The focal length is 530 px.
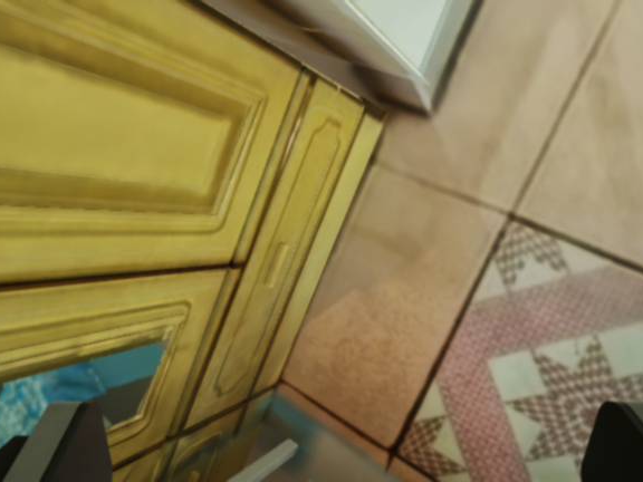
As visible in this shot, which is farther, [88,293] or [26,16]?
[88,293]

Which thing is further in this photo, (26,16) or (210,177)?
(210,177)

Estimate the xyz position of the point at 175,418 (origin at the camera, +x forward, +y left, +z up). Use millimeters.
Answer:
(816, 229, -279)

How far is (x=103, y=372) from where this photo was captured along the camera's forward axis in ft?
1.95

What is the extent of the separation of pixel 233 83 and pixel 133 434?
49.8 centimetres

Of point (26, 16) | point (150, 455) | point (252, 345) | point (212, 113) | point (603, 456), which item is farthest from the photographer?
point (252, 345)

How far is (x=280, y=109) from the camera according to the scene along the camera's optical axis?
0.70 metres

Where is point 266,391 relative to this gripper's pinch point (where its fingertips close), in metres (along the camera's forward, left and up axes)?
(1.003, 0.121, -0.282)

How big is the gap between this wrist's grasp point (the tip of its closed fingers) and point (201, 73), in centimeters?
50.5

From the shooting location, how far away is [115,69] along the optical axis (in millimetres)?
454

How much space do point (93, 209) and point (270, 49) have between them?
0.29 m

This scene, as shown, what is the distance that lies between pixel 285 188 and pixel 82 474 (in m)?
0.73

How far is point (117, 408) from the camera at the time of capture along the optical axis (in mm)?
661

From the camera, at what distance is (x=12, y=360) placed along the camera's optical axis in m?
0.49

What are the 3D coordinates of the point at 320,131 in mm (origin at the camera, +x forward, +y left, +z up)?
(820, 2, 170)

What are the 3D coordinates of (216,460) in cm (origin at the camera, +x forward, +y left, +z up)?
(101.9, 20.6, -42.7)

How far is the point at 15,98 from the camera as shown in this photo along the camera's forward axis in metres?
0.38

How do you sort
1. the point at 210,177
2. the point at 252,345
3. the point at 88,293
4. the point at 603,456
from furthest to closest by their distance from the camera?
the point at 252,345 → the point at 210,177 → the point at 88,293 → the point at 603,456

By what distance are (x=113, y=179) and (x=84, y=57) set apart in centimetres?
11.8

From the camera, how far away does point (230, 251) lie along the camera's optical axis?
0.74 meters

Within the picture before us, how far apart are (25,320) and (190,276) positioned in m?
0.23

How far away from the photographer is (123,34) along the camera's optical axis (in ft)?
1.45

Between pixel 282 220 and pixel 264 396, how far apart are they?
452mm

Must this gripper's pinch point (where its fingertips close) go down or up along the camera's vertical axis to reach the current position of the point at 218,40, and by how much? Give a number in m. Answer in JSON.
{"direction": "up", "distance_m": 0.242}

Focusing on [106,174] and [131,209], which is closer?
[106,174]

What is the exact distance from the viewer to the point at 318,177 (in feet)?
2.89

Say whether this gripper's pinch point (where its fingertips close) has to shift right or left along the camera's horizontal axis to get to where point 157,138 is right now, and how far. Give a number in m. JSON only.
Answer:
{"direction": "left", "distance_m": 0.170}
